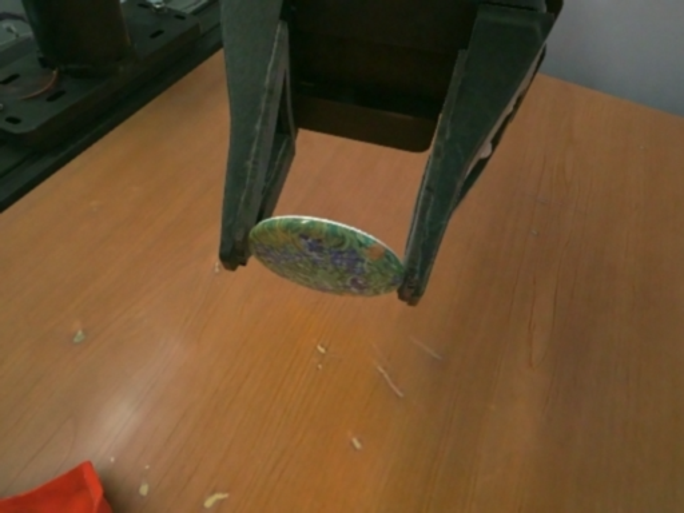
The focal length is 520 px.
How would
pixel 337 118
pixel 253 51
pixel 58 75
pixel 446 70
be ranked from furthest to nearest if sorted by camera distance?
pixel 58 75
pixel 337 118
pixel 446 70
pixel 253 51

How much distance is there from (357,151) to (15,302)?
245mm

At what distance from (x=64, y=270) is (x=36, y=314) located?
0.102 ft

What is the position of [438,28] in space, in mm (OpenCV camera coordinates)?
(28, -66, 151)

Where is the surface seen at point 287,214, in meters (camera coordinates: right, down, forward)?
(-0.036, -0.028, 0.347)

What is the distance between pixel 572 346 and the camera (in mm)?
301

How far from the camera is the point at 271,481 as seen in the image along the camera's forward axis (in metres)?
0.237

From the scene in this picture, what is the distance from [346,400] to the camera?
0.872 ft

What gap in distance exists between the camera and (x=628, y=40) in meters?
0.522

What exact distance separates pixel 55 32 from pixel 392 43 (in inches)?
12.11

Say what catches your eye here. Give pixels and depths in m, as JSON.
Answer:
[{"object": "round brooch", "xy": [358, 253], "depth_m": 0.127}]

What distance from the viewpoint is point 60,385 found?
0.256 m

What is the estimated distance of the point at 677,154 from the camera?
43.8 cm

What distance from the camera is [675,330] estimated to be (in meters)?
0.316

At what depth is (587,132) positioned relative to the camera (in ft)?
1.461

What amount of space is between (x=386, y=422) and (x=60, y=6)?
33.7 cm

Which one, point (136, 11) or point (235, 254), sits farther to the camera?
point (136, 11)

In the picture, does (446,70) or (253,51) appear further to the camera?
(446,70)
